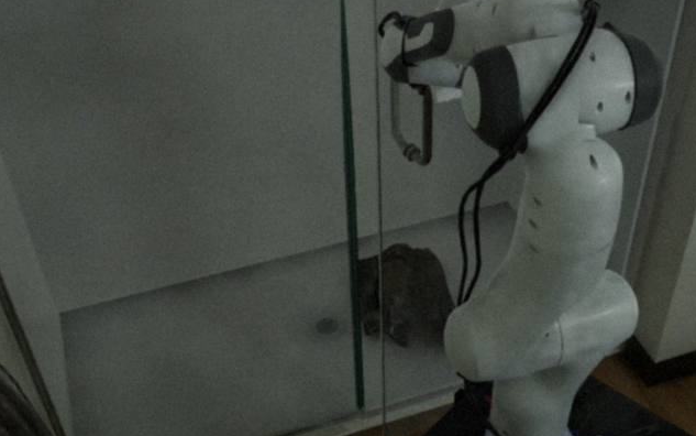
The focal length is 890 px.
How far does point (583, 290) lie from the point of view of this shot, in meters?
1.015
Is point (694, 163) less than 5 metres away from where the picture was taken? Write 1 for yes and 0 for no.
1
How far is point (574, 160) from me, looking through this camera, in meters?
0.918
